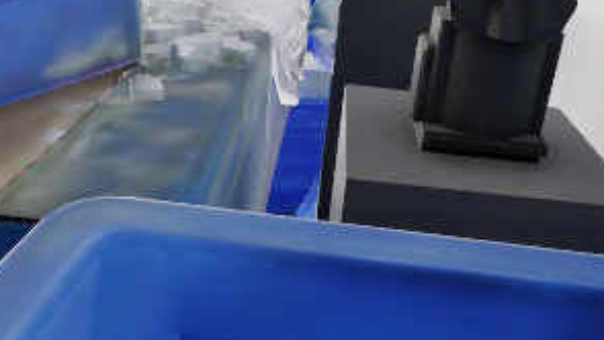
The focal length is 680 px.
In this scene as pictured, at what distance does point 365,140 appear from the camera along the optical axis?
0.347 metres

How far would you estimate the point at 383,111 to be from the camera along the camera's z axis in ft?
1.279

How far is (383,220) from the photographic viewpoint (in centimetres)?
31.2

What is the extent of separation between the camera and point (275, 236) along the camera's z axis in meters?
0.224

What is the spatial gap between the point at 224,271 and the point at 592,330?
12.2 cm

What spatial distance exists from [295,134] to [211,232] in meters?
1.608

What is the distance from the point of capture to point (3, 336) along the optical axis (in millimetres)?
168

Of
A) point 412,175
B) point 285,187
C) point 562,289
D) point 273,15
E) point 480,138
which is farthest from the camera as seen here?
point 285,187

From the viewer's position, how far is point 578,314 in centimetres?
21.6

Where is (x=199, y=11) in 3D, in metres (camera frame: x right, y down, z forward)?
(-0.074, -0.115, 0.494)

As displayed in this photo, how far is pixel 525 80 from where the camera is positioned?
1.067ft

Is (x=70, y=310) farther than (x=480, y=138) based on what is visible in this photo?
No

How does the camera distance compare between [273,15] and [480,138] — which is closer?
[480,138]

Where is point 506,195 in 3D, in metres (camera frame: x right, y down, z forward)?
(0.094, 0.012, 0.303)

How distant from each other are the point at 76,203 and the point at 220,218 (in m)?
0.048

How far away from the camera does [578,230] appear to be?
1.013 ft

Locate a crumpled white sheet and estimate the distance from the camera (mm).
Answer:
(289, 23), 566 mm

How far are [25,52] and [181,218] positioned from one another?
14.3 cm

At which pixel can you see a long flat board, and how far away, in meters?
[5, 146], 0.289 meters
